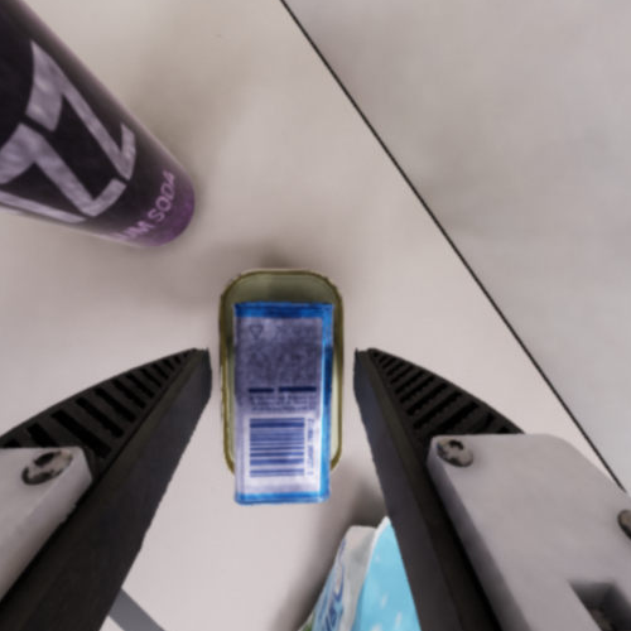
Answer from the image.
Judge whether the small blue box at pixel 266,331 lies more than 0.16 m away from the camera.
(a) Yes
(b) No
b
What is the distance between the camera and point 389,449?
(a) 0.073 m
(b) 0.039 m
a
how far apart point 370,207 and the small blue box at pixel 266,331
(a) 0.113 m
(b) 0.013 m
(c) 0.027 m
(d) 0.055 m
a
